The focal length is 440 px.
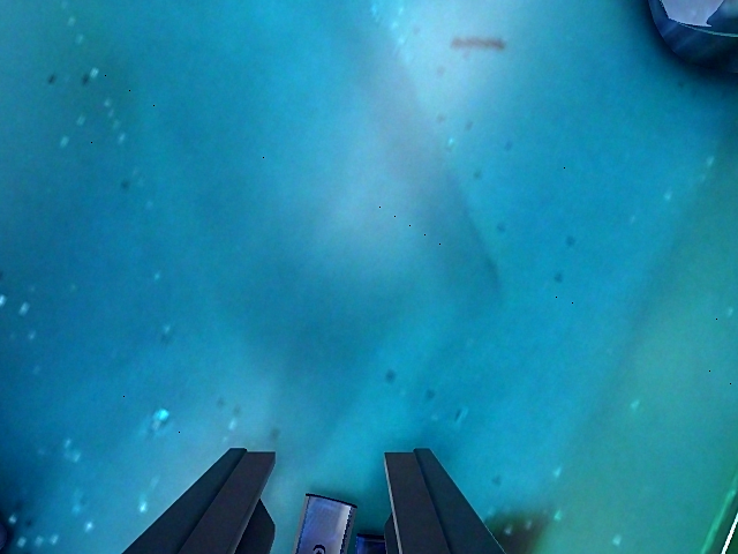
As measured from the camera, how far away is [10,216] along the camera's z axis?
0.431ft

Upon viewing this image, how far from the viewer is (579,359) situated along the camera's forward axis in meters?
0.13

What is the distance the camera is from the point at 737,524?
0.435 feet

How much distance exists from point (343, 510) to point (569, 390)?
7.5cm

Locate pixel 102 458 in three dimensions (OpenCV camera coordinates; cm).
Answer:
(-8.0, 5.4, 12.9)

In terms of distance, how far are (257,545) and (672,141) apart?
15.9 centimetres

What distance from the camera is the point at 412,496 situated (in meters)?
0.09

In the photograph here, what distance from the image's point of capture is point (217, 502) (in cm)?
8.5

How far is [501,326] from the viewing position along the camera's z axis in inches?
5.22

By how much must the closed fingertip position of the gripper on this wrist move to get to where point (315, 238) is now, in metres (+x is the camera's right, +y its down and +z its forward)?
(-0.006, -0.067, 0.021)

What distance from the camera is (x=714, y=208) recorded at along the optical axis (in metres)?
0.14

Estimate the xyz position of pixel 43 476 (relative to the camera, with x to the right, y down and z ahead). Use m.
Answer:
(-0.097, 0.059, 0.128)

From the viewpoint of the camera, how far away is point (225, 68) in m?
0.13

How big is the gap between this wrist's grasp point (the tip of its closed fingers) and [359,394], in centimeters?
2.9

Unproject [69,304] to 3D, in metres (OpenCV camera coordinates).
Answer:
(-0.091, 0.008, 0.131)

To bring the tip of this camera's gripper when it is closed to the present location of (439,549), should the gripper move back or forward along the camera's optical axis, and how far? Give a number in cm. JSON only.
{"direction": "back", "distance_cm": 4.1}

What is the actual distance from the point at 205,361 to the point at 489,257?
9.1cm

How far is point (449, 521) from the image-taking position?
0.256ft

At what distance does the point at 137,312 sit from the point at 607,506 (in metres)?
0.15

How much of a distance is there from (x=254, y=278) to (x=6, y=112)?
0.304 feet

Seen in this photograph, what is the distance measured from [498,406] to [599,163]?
0.260 ft

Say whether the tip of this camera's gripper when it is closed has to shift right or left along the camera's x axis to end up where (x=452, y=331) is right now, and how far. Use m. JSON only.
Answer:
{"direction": "right", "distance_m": 0.035}
